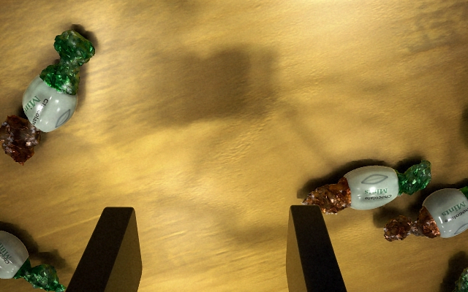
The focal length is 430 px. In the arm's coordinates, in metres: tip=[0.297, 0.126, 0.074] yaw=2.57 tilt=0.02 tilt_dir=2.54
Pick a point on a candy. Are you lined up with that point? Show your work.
Candy: at (446, 221)
Where the gripper would land: (218, 112)
Offset right in the picture ≈ 0.104 m
Offset up in the picture ≈ -0.049 m
Picture right, in the arm's axes = (cos(yaw), sin(yaw)) = (cos(2.57), sin(2.57)) = (-0.841, 0.541)
Picture up, in the arm's axes = (-sin(yaw), cos(yaw)) = (-0.541, -0.841)
Move = offset right * picture right + offset up * picture up = 0.104 * (-0.841, 0.541) + (-0.049) * (-0.541, -0.841) = (-0.061, 0.097) m
New position = tip + move = (0.297, 0.126) + (-0.061, 0.097) = (0.236, 0.223) m
Length of the move = sqrt((-0.061)^2 + 0.097^2) = 0.115 m
Lined up (within 0.02 m)? 0.115 >= 0.02, so no
